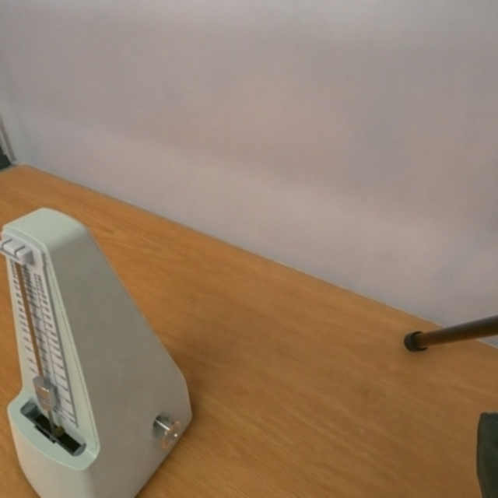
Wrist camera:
How far should you strafe to line up with the black music stand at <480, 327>? Answer: Around 15.6 centimetres to the right.
In the wrist view, how should the gripper be shifted to sit in line with pixel <303, 467>? Answer: Go 4.4 centimetres to the right and 18.4 centimetres down.
Need to align with pixel <487, 112>: what's my horizontal and vertical correction? Answer: 18.7 centimetres to the right and 6.8 centimetres up.
Right or left: which way to slide the gripper toward the white metronome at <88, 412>? Answer: Pretty sure it's left.
Tell me whether the jaws would still fall short of the black music stand once pushed 44 centimetres along their axis. Yes or no? Answer: no
how far r the fingers from pixel <459, 390> Answer: Distance is 34.9 centimetres.
